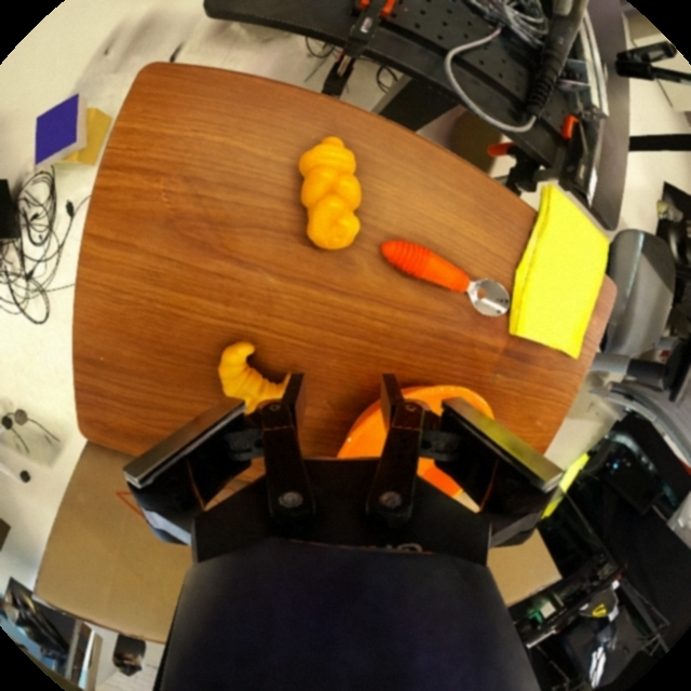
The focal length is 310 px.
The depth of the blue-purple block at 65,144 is 19 inches.
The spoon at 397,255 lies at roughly 9 inches from the camera.
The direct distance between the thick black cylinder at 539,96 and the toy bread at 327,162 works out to 10 inches.
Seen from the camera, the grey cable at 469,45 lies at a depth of 7 inches.
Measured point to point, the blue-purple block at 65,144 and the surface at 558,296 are 46 inches apart.
